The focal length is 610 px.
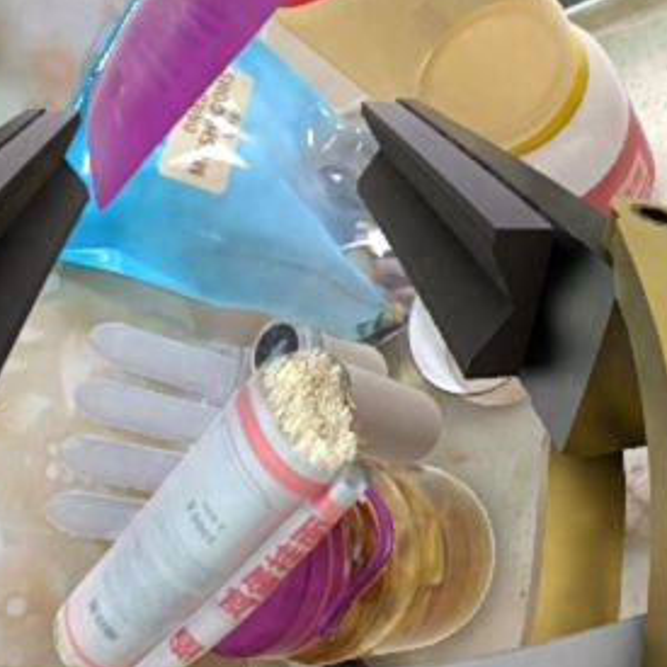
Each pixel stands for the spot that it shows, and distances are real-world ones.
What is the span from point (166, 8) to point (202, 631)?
311 mm

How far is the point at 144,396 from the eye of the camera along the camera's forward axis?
0.394m

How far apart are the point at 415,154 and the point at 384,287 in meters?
0.411

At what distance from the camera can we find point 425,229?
9.4 cm

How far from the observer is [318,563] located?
0.994 feet

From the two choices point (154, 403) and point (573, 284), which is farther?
point (154, 403)

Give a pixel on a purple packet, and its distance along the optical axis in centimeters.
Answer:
[149, 69], 21.6 centimeters

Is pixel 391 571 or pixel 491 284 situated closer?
pixel 491 284

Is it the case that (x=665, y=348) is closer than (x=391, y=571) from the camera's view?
Yes

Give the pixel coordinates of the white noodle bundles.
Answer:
(231,525)

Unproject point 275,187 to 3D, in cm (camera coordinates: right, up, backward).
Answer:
(-4.4, 11.3, -46.0)

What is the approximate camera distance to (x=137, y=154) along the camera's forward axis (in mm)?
198

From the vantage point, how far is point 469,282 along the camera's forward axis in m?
0.079

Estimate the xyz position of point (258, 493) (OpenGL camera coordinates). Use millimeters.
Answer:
(-33, -74, -271)

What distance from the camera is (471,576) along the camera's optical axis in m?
0.408

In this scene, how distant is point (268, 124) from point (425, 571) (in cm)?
37.7

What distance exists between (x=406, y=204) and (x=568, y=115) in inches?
10.70

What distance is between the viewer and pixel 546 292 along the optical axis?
6.7cm

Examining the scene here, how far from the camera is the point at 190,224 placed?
1.407ft
